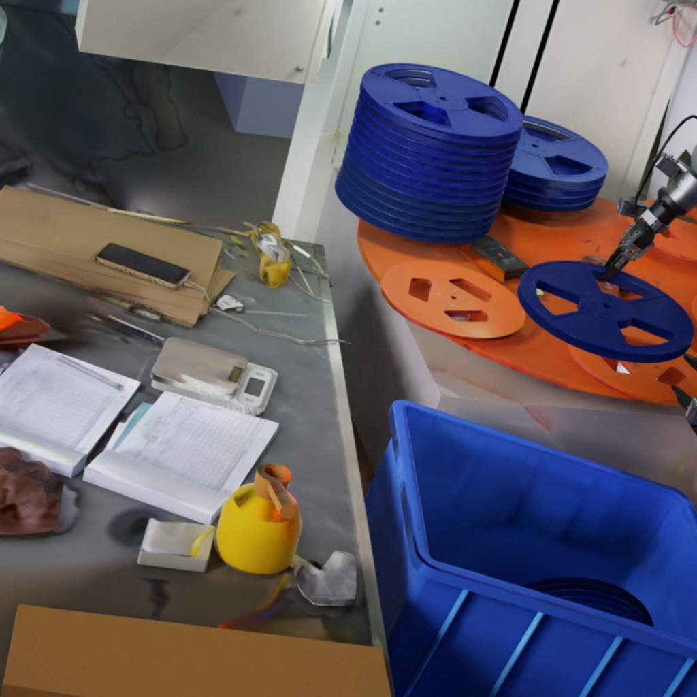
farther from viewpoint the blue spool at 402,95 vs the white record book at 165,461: blue spool
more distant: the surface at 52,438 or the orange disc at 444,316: orange disc at 444,316
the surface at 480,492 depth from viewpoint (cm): 342
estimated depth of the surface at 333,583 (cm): 284
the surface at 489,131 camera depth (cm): 368
